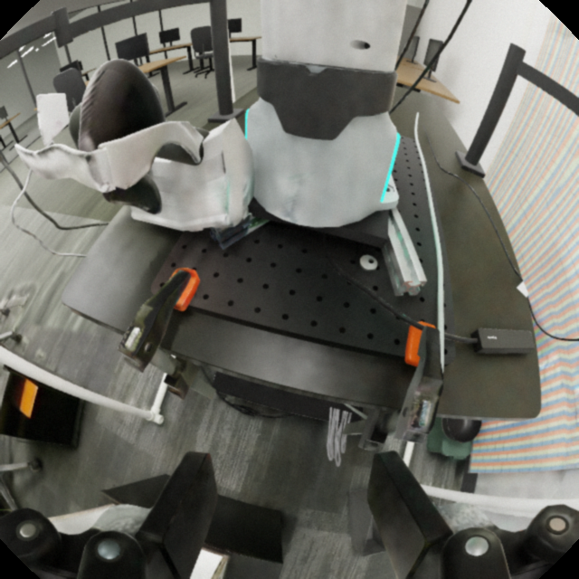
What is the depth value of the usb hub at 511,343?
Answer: 20.9 centimeters.
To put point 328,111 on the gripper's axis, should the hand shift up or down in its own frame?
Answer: Up.
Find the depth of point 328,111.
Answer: 15.4 centimeters.
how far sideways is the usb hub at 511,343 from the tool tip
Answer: Right: 23.9 centimeters.
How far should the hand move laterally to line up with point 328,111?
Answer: Right: 2.7 centimeters.
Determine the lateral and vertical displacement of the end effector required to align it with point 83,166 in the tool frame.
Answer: Left: 11.3 centimeters and up: 12.6 centimeters.
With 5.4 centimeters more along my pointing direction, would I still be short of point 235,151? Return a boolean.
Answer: True
